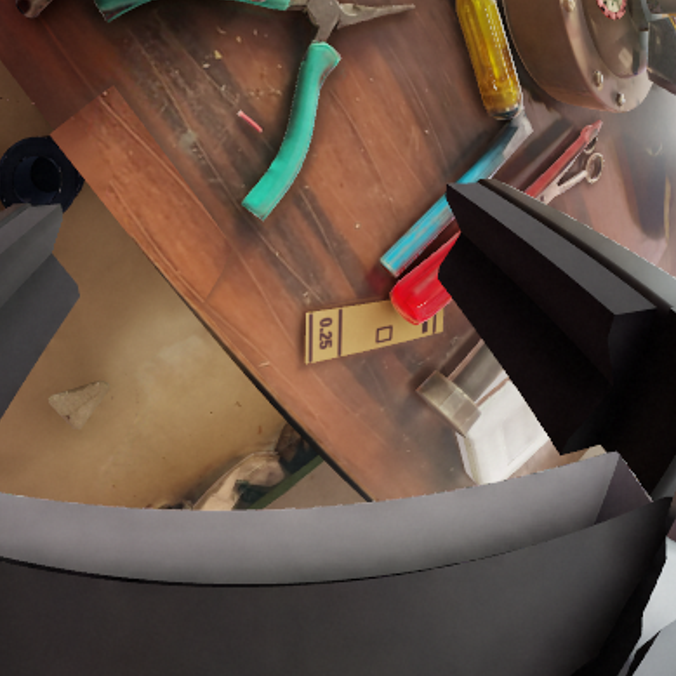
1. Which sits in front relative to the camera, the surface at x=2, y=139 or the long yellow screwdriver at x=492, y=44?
Of the surface at x=2, y=139 and the long yellow screwdriver at x=492, y=44, nearest the camera position is the long yellow screwdriver at x=492, y=44.
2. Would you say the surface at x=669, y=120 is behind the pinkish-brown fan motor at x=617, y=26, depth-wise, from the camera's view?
Yes.
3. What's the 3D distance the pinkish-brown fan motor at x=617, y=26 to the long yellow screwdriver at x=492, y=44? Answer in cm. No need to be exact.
Between the pinkish-brown fan motor at x=617, y=26 and the long yellow screwdriver at x=492, y=44, the distance is 8 cm.
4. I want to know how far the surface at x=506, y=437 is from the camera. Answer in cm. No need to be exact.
Seen from the camera, the surface at x=506, y=437 lies at a depth of 38 cm.
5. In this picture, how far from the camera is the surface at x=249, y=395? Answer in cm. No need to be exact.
The camera is separated from the surface at x=249, y=395 by 118 cm.
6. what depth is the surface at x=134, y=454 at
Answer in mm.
In camera coordinates, the surface at x=134, y=454 has a depth of 1115 mm.
